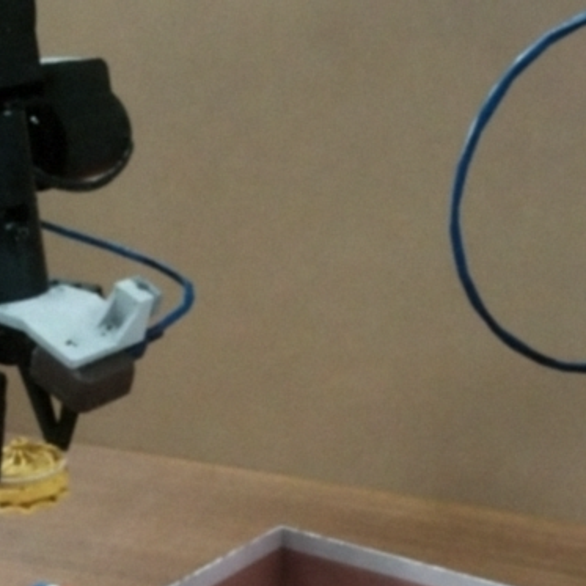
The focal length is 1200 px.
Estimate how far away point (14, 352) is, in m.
0.649
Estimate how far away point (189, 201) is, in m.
1.064
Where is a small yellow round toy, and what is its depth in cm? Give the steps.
Position in the image: (22, 472)
Opposite edges: (21, 438), (28, 513)
Apparent size = √((28 − 21)² + (513 − 438)²) = 75 px
Real size ≈ 4.5 cm
Distance from the camera = focal length × real size ÷ apparent size = 1200 × 4.5 ÷ 75 = 72.0 cm
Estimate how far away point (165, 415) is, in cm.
114.7
